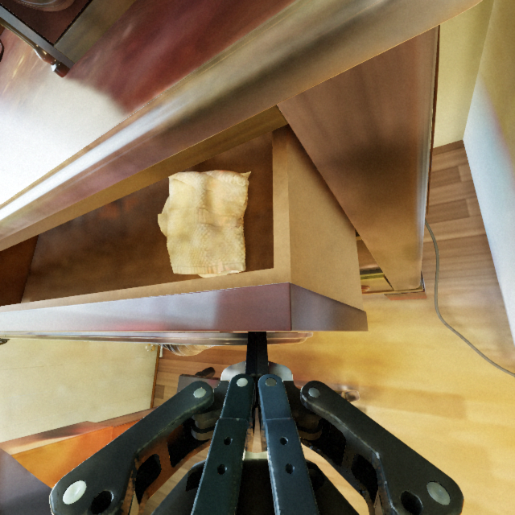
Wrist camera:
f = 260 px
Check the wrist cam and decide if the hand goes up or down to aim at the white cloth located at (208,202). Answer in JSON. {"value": "up"}
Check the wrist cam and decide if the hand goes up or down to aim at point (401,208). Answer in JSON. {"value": "up"}
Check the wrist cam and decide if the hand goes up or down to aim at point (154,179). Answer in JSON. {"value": "up"}
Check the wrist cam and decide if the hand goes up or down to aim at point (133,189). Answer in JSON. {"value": "up"}
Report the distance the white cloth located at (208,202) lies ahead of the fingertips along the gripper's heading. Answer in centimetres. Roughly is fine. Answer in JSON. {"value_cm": 20}
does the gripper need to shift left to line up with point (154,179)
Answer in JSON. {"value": true}
